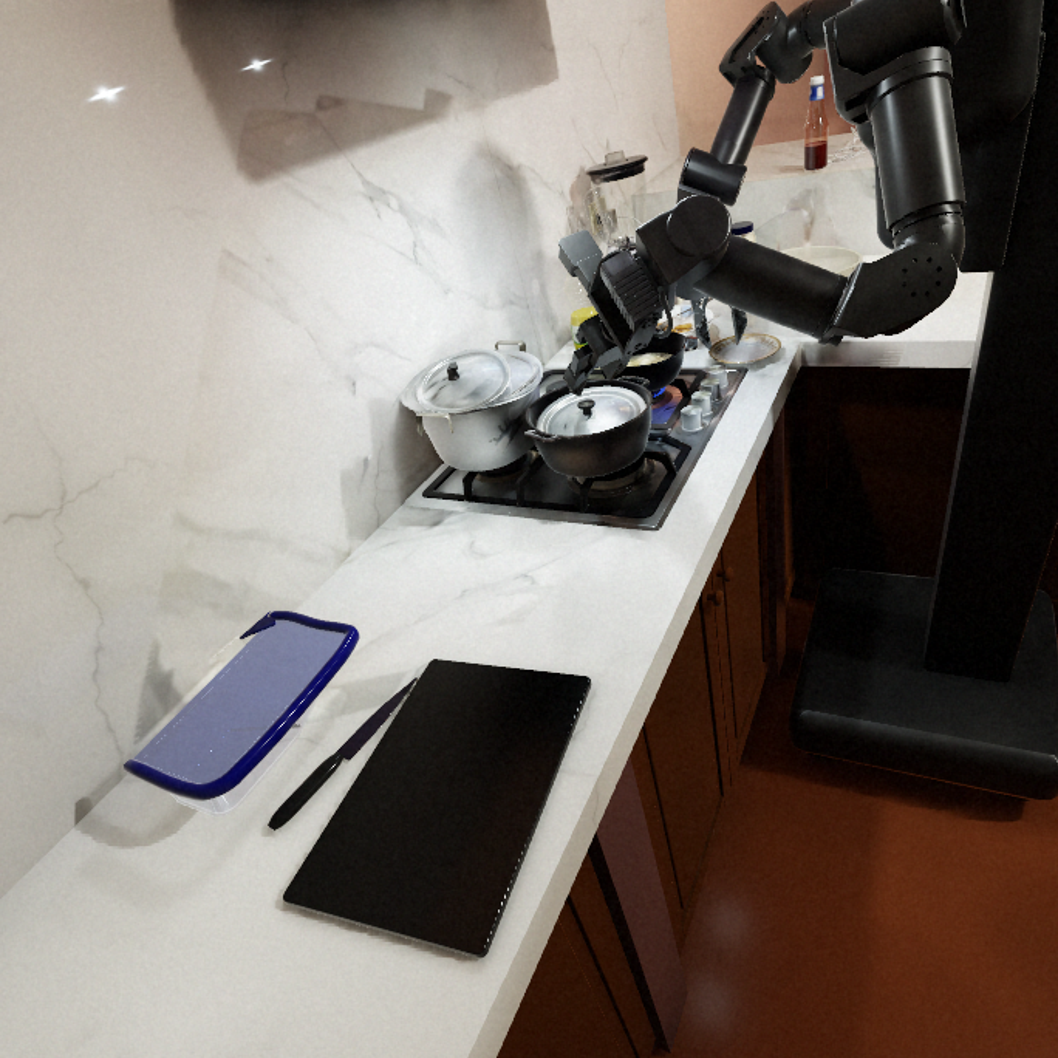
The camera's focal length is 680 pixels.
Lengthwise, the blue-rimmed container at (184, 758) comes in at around 26.4 centimetres.
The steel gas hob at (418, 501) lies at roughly 125.1 centimetres from the camera.
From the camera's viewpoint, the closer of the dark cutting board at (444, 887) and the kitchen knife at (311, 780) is the dark cutting board.
